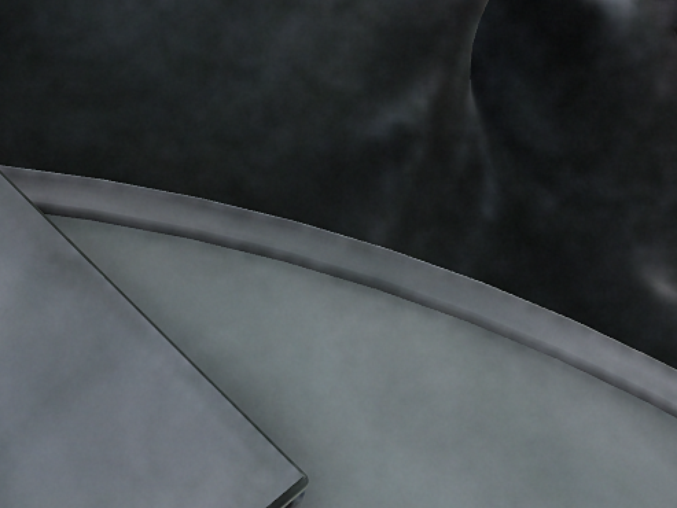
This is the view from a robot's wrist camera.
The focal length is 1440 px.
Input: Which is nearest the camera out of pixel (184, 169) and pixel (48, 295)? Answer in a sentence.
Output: Checking pixel (184, 169) against pixel (48, 295), the one with less depth is pixel (48, 295).
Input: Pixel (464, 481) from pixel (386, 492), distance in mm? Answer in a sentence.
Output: The distance from pixel (464, 481) to pixel (386, 492) is 20 millimeters.
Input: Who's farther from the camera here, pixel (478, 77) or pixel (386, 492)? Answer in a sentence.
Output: Of the two, pixel (478, 77) and pixel (386, 492), the farther is pixel (478, 77).
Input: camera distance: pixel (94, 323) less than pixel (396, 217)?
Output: yes
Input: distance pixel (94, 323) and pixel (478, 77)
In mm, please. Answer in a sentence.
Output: As the crow flies, pixel (94, 323) to pixel (478, 77) is 299 millimeters.
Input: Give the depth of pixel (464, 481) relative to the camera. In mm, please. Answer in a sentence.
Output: From where the picture was taken, pixel (464, 481) is about 356 millimeters away.
